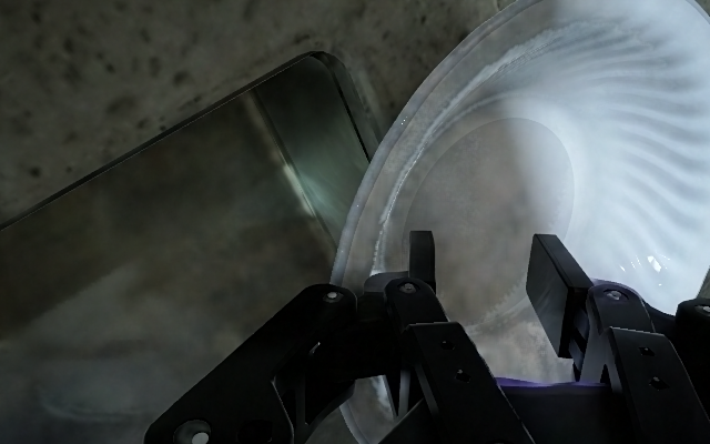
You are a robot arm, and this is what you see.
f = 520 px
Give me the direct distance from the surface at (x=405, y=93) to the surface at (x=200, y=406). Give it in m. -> 0.121 metres
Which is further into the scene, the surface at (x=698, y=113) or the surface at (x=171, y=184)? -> The surface at (x=171, y=184)
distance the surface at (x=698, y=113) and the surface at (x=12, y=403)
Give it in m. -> 0.375 metres
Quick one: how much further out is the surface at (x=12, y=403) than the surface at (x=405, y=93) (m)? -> 0.130 metres
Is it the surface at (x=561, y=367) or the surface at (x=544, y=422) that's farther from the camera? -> The surface at (x=561, y=367)
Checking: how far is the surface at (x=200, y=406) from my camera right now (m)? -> 0.087 metres
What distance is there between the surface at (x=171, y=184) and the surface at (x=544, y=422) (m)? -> 0.261 metres
